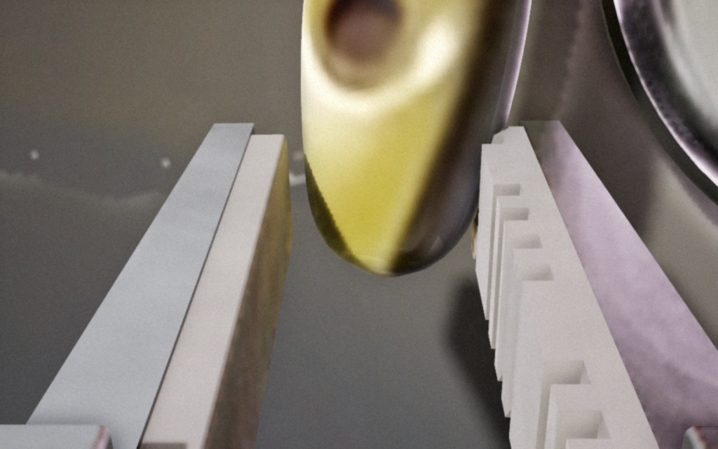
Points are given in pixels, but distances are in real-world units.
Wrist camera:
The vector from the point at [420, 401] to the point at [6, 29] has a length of 3.6 in.
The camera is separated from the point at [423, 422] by 5.3 in.
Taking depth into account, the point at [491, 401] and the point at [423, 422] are 0.4 in apart.
